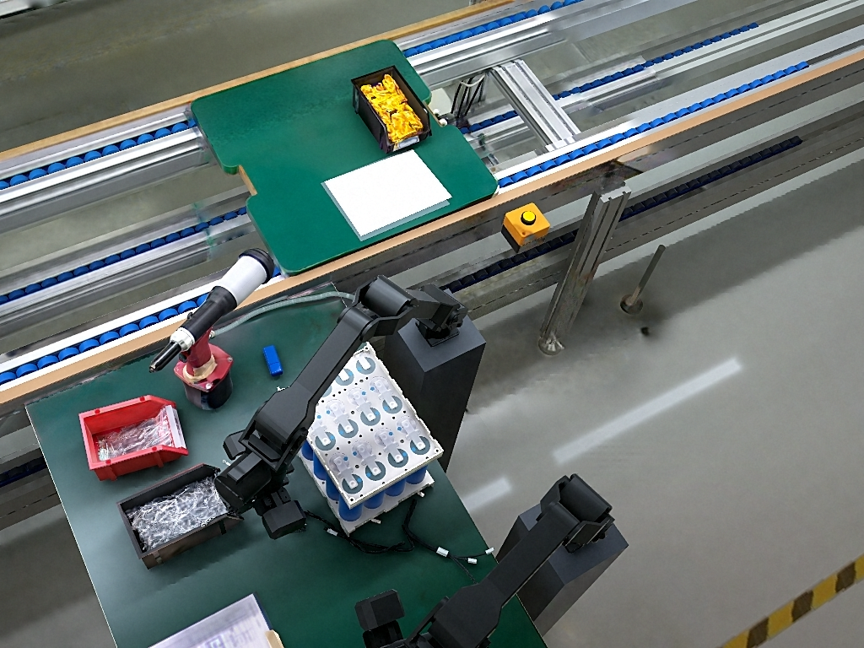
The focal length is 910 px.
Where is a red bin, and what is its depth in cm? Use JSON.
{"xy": [149, 407], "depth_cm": 157.5}
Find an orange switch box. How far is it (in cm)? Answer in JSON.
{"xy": [533, 227], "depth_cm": 188.0}
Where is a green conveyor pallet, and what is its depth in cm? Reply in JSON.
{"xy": [295, 153], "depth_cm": 189.9}
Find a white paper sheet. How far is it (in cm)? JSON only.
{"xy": [399, 174], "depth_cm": 189.3}
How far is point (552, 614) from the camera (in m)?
1.857
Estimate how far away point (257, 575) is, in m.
1.490
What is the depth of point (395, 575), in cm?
151.3
